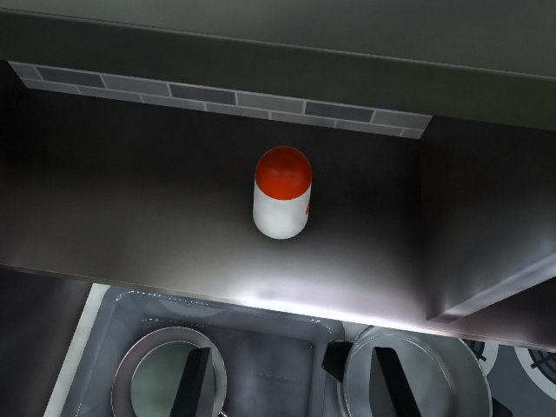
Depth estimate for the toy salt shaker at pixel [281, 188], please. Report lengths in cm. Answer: 18.3 centimeters
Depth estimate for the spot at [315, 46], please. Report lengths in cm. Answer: 6.2 centimeters
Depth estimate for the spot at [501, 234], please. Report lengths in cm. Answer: 14.7 centimeters
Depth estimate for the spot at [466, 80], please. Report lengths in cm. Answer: 6.3 centimeters
